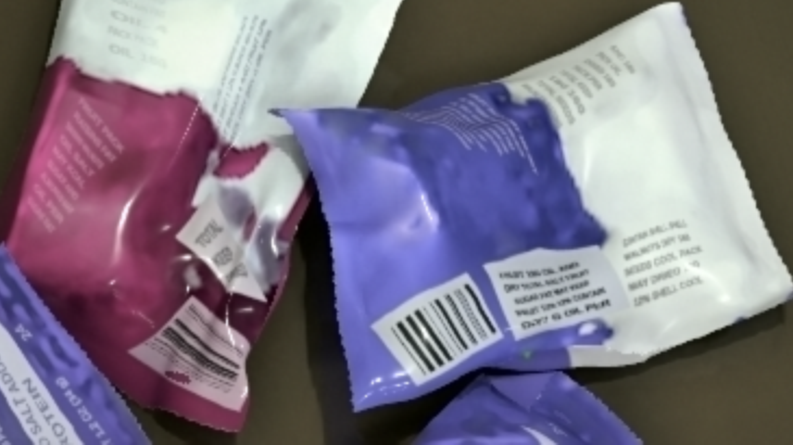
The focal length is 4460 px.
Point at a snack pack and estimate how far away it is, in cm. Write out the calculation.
Location: (492, 220)
Edges: (500, 78), (578, 366)
Span in pixels = √((578 − 500)² + (366 − 78)²) = 298 px
True span ≈ 6.5 cm
Distance from the camera = focal length × true span ÷ span in pixels = 4460 × 6.5 ÷ 298 = 97.3 cm
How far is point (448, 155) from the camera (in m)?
0.918
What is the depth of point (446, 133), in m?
0.921
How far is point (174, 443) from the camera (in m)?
0.924
